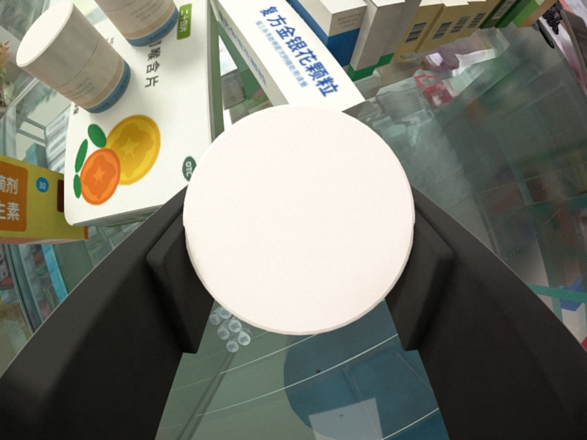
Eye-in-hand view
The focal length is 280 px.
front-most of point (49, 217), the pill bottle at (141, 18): the pill bottle at (141, 18)
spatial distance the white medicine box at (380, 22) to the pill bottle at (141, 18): 0.134 meters
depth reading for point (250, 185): 0.045 meters
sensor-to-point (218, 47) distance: 0.177 meters
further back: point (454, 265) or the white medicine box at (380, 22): the white medicine box at (380, 22)
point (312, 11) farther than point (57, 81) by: 0.034 meters
